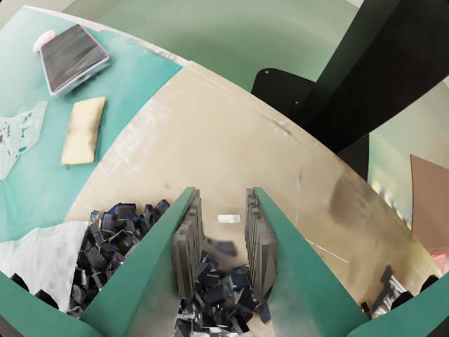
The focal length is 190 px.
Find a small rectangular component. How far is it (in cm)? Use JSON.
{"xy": [220, 217], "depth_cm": 11.1}
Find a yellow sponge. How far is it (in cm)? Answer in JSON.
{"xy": [76, 151], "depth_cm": 13.1}
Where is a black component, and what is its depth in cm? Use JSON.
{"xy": [93, 258], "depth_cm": 8.9}
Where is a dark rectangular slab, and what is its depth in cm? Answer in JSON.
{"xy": [86, 57], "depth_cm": 14.5}
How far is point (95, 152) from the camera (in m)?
0.131
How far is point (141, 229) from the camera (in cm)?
10.8
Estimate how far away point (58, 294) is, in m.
0.061
